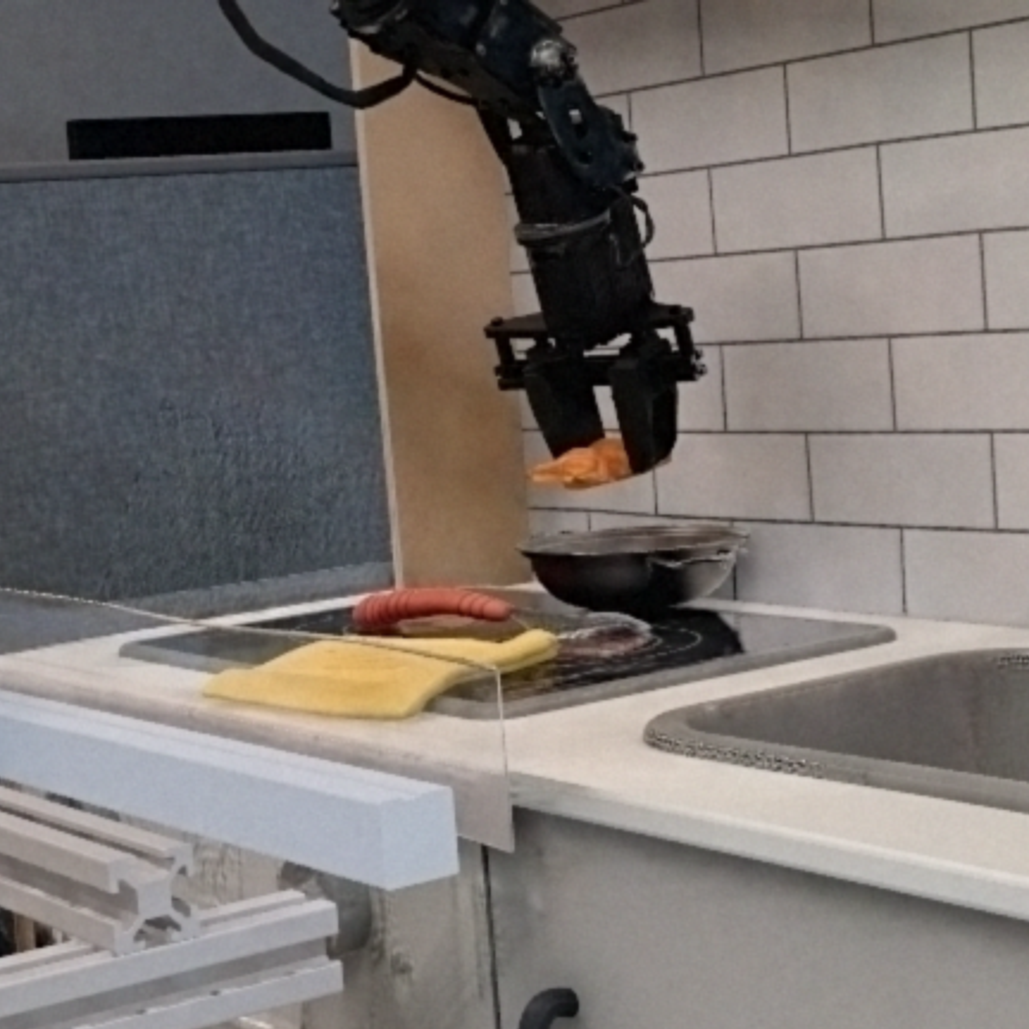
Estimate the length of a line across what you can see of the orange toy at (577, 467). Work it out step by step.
Actual span ≈ 4.4 cm
Edges: (528, 480), (626, 456)
Span in pixels = √((626 - 528)² + (480 - 456)²) = 101 px
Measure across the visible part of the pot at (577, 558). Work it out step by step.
Actual span ≈ 8.3 cm
Edges: (533, 573), (733, 562)
Span in pixels = √((733 - 533)² + (573 - 562)²) = 200 px
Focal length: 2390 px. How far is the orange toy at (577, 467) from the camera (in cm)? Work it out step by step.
Depth = focal length × actual span / span in pixels = 2390 × 4.4 / 101 = 104.1 cm
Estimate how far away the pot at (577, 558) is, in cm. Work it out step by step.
Depth = focal length × actual span / span in pixels = 2390 × 8.3 / 200 = 99.2 cm
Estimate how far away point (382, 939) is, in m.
0.798
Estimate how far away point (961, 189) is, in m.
0.897
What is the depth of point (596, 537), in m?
1.054
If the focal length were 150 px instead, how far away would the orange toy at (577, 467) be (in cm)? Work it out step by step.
Depth = focal length × actual span / span in pixels = 150 × 4.4 / 101 = 6.5 cm
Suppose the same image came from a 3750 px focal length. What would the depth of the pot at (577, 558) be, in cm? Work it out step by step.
Depth = focal length × actual span / span in pixels = 3750 × 8.3 / 200 = 155.6 cm
